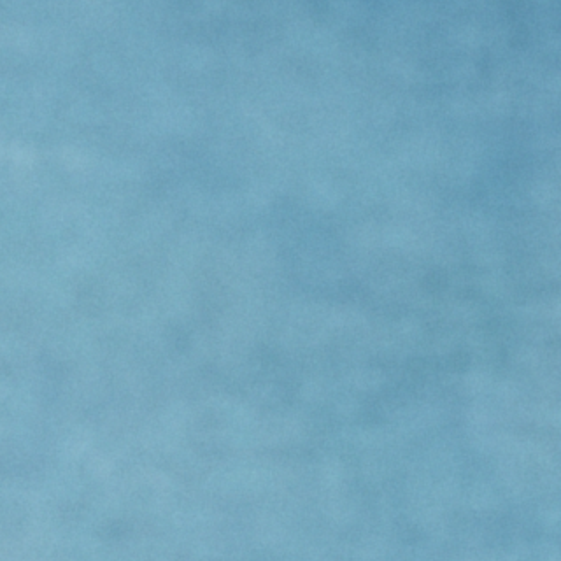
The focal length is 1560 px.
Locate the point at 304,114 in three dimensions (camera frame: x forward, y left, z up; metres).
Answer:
(0.421, -0.006, 0.045)

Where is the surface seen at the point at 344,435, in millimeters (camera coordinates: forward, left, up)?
(448, -18, -44)

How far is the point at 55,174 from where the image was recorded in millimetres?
418

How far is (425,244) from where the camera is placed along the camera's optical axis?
0.434 meters

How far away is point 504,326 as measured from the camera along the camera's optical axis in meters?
0.444

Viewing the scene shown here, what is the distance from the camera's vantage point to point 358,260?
434mm

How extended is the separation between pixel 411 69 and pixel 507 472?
0.401 feet

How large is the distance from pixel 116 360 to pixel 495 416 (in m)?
0.110

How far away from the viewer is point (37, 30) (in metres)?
0.407

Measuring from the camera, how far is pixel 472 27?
0.418 meters

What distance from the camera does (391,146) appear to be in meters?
0.425

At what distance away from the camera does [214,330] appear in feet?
1.428

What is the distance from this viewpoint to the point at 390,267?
1.428 feet

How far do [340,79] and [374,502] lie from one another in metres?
0.124

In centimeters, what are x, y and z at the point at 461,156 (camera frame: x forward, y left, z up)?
(42.8, -5.0, 3.4)

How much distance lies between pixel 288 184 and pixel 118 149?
47mm
